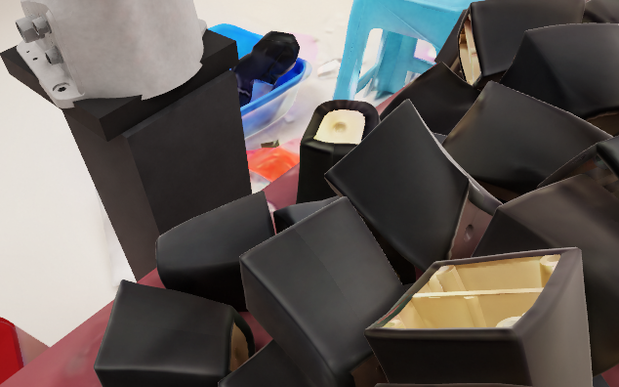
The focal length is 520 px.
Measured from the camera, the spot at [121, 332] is 0.259 meters away.
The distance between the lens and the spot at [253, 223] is 0.315 meters.
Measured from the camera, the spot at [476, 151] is 0.314 meters away.
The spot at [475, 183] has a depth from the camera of 0.261 meters.
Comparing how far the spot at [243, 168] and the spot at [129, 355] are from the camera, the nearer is the spot at [129, 355].
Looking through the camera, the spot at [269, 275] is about 0.216 meters away.
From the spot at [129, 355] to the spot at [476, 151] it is 0.222 meters.
